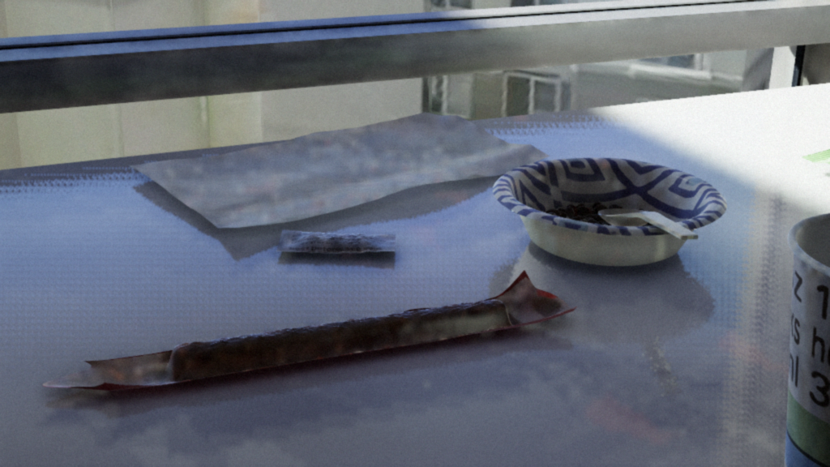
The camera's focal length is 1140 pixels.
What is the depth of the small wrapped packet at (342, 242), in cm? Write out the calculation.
Actual size ≈ 7.5 cm
Edges: (279, 240), (394, 245)
Apparent size = sqrt((394 - 279)^2 + (245 - 240)^2) = 115 px
Depth = focal length * actual size / apparent size = 1140 * 7.5 / 115 = 74.3 cm
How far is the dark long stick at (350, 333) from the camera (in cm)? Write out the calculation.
Actual size ≈ 26.0 cm
Edges: (82, 389), (550, 292)
Apparent size = sqrt((550 - 82)^2 + (389 - 292)^2) = 478 px
Depth = focal length * actual size / apparent size = 1140 * 26.0 / 478 = 62.0 cm
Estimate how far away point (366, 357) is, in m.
0.599
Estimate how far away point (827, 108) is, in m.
1.111
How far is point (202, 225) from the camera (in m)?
0.776
